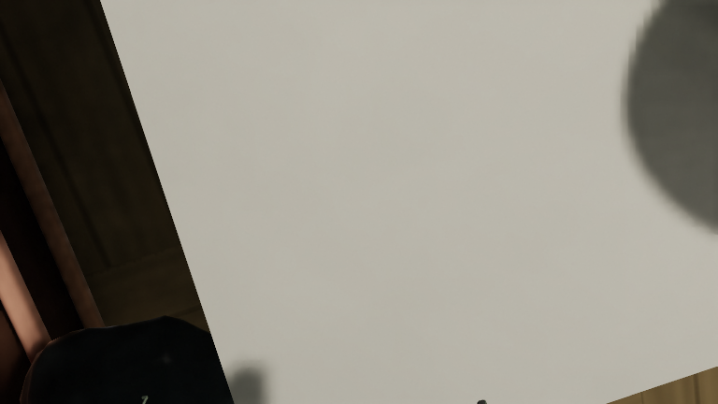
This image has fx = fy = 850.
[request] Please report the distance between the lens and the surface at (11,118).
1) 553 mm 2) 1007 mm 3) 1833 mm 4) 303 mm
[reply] 1
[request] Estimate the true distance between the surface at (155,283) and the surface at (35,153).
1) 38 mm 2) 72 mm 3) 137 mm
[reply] 3
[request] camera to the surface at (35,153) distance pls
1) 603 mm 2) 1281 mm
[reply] 1
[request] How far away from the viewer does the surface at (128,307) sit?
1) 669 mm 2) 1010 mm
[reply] 1
